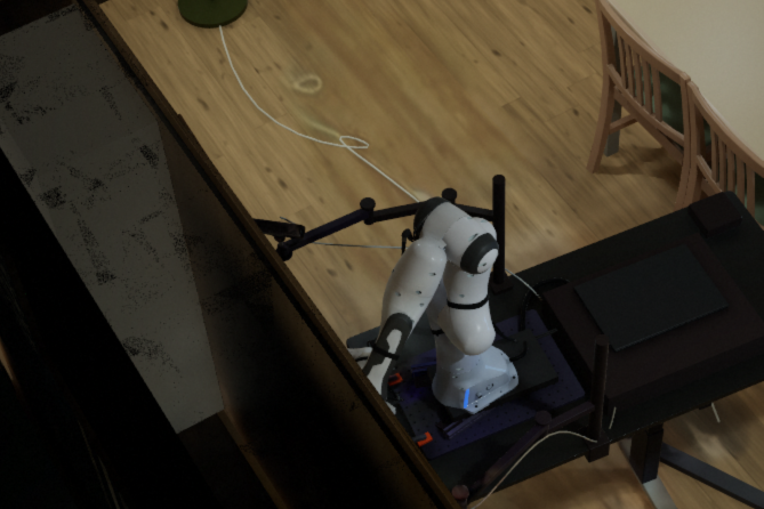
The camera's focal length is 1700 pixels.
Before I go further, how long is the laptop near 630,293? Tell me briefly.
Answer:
Roughly 0.34m at its longest.
